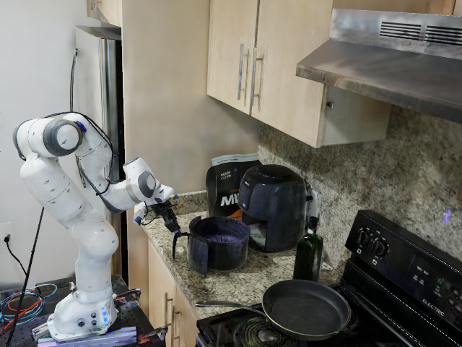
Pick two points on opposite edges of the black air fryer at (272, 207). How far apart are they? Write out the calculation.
Real size ~ 37.7 cm
Opposite edges: (272, 164), (272, 253)
Size in pixels = 253 - 164 = 89 px
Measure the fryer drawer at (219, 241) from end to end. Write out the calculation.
Real size ~ 25.9 cm
Opposite edges: (187, 249), (248, 235)
Size in pixels = sqrt((248 - 187)**2 + (249 - 235)**2) = 63 px
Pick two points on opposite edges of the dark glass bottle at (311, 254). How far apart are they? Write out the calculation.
Real size ~ 8.9 cm
Opposite edges: (296, 253), (321, 256)
Size in pixels = sqrt((321 - 296)**2 + (256 - 253)**2) = 25 px
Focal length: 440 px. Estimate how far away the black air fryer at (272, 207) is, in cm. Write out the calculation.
Depth = focal length * real size / size in pixels = 440 * 37.7 / 89 = 186.4 cm
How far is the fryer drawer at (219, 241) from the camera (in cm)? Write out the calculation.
Depth = focal length * real size / size in pixels = 440 * 25.9 / 63 = 180.9 cm
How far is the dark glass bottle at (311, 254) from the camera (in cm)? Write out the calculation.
Depth = focal length * real size / size in pixels = 440 * 8.9 / 25 = 156.6 cm
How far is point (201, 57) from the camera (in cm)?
195.3
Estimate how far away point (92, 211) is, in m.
1.397
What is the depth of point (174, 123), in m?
2.008
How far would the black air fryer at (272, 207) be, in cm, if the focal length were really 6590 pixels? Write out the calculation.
Depth = focal length * real size / size in pixels = 6590 * 37.7 / 89 = 2791.5 cm
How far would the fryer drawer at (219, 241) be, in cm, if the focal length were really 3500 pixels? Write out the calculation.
Depth = focal length * real size / size in pixels = 3500 * 25.9 / 63 = 1438.9 cm
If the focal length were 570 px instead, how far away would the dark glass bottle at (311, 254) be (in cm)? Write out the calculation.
Depth = focal length * real size / size in pixels = 570 * 8.9 / 25 = 202.9 cm
